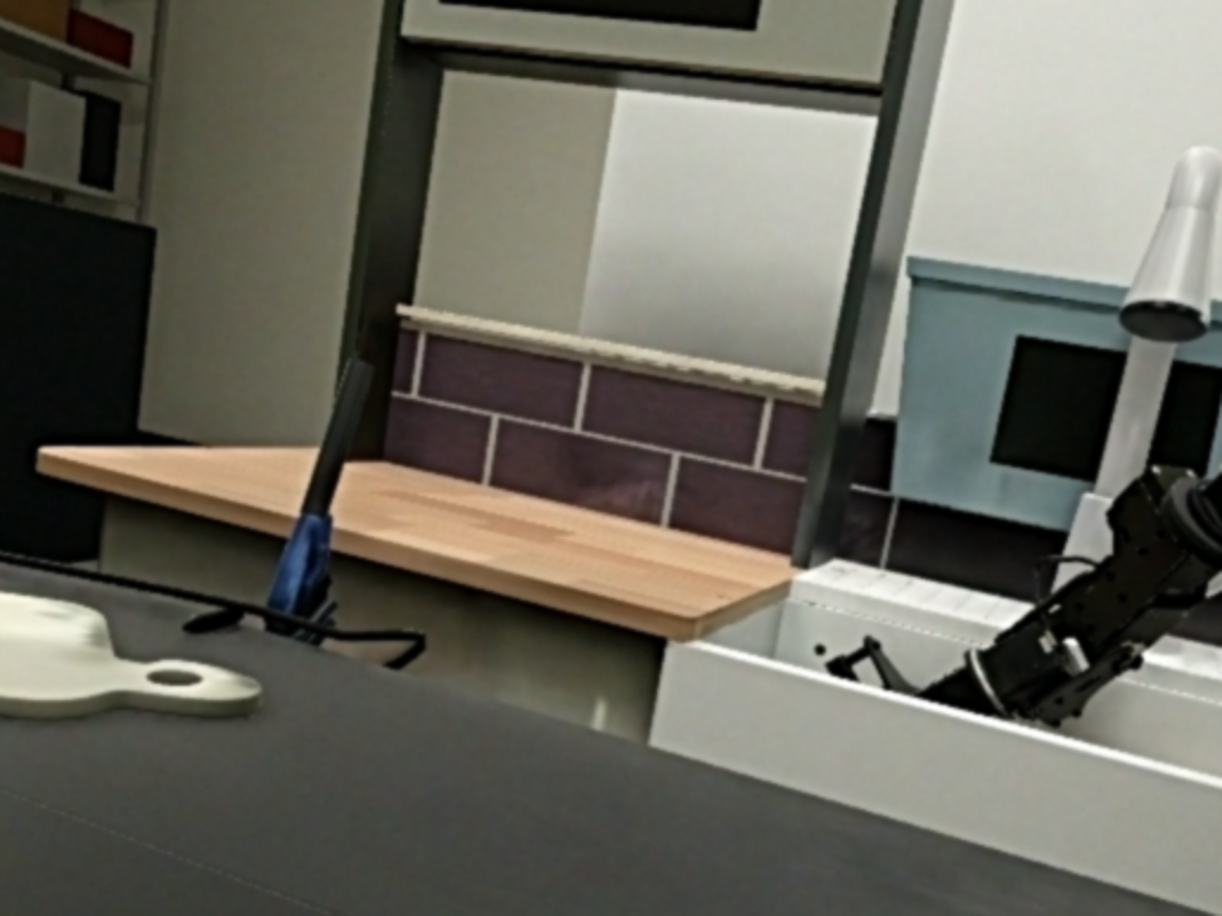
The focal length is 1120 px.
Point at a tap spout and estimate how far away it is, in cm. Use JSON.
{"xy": [1175, 307], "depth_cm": 50.2}
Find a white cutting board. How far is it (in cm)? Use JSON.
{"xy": [27, 653], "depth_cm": 35.1}
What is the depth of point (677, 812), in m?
0.339
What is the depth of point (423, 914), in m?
0.253
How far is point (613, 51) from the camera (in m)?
0.682
